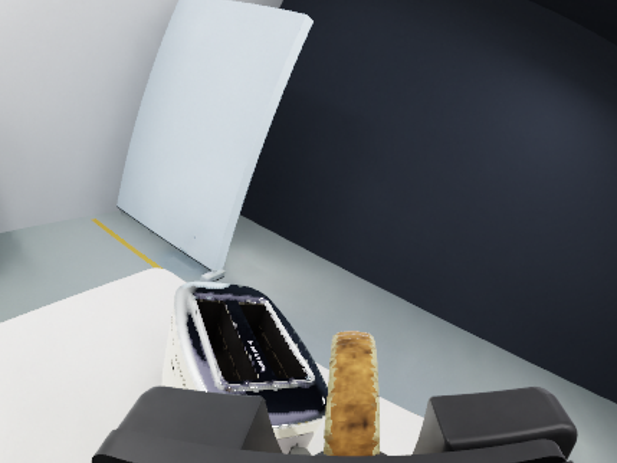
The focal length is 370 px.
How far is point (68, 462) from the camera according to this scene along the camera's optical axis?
314 millimetres

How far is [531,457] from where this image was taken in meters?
0.030

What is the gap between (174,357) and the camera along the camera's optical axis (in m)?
0.394

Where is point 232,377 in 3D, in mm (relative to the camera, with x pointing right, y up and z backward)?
(-96, -176, -415)

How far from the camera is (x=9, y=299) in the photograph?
129.5 cm

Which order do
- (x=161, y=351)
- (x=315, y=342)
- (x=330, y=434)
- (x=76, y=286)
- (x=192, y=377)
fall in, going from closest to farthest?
(x=330, y=434), (x=192, y=377), (x=161, y=351), (x=76, y=286), (x=315, y=342)

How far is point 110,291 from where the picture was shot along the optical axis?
0.657 meters

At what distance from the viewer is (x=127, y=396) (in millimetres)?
453

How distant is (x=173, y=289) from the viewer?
2.474 ft

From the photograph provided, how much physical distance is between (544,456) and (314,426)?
0.358 metres

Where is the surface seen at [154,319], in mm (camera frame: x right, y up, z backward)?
(-294, -163, -638)

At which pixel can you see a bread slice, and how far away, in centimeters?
(351, 403), 12.3 centimeters

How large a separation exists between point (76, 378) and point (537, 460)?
0.582 metres

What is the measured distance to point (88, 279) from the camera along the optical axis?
1.710 metres

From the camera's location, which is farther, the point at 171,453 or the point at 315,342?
the point at 315,342

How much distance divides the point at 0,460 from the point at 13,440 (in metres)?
0.036

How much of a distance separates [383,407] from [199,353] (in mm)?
424

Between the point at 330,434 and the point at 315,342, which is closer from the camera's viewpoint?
the point at 330,434
